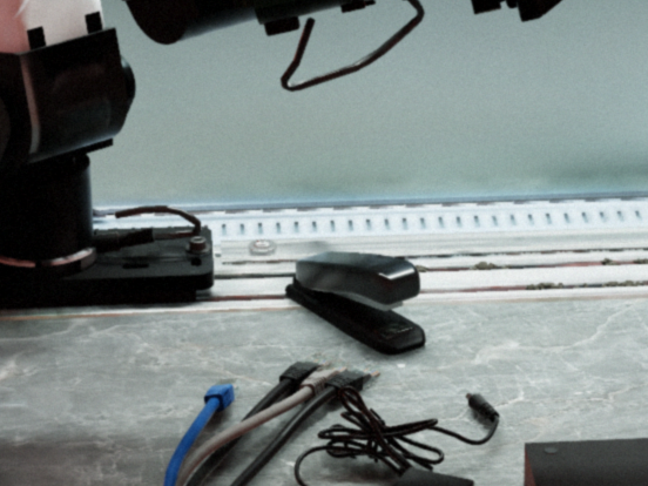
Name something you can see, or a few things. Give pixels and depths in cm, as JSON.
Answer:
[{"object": "gray ethernet cable", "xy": [255, 420], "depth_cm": 155.6}, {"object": "black stapler", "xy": [371, 296], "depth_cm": 165.9}, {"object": "blue ethernet cable", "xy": [214, 397], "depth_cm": 158.3}]

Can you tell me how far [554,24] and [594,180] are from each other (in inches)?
11.18

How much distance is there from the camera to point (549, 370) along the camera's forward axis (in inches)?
64.71

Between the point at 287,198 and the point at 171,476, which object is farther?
the point at 287,198

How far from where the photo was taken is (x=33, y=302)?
5.674ft

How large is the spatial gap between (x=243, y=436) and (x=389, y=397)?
0.088 metres

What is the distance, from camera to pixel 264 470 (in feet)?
5.069

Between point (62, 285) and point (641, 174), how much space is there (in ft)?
1.279

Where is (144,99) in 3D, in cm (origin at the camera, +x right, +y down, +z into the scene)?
(-12.0, -9.6, 201.2)

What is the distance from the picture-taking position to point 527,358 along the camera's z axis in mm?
1657

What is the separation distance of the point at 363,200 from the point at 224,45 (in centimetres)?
29.2

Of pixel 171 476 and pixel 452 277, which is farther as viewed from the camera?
pixel 452 277

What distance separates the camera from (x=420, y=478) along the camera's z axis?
148.2 cm

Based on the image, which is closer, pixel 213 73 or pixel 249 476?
pixel 249 476

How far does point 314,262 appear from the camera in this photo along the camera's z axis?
170.5 centimetres

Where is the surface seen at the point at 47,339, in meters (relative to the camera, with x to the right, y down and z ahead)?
(-0.155, 0.054, 1.687)

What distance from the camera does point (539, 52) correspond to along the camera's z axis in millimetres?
2083

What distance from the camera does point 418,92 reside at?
2.017m
